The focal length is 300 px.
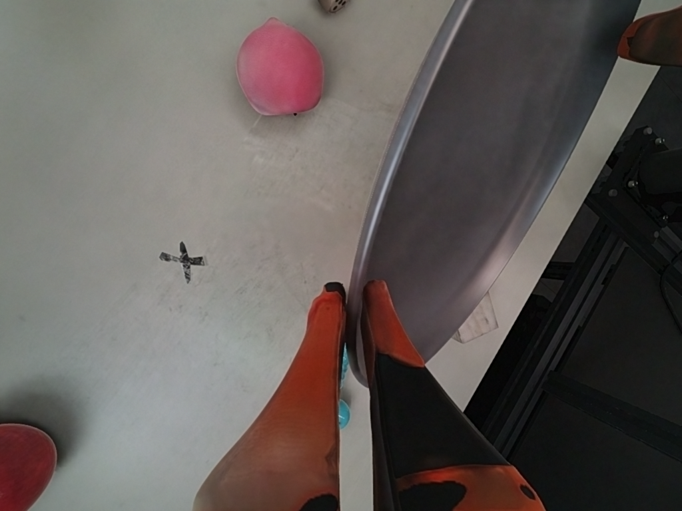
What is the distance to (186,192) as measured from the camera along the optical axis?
30.3 centimetres

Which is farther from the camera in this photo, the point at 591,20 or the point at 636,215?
the point at 636,215

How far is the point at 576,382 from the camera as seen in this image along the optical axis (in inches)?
15.70

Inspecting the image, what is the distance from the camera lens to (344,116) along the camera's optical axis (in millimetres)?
339

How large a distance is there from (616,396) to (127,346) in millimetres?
660

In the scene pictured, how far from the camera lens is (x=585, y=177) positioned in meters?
0.424

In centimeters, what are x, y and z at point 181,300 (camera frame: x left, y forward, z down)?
(16.0, 30.4, 4.5)

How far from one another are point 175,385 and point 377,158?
0.323m

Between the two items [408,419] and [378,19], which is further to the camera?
[378,19]

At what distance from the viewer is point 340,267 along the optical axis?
34.3 cm

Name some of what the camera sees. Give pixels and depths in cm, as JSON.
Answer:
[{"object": "pink toy peach", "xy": [267, 78], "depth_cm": 25.1}]

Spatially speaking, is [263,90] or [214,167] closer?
[263,90]

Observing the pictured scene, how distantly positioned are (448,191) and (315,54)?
208 mm

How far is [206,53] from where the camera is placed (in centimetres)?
30.4

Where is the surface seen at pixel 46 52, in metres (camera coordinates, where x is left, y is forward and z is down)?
(0.265, 0.273, -0.182)

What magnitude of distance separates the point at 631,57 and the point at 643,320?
490mm

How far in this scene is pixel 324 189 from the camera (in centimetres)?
33.6

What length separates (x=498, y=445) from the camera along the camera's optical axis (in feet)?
1.375
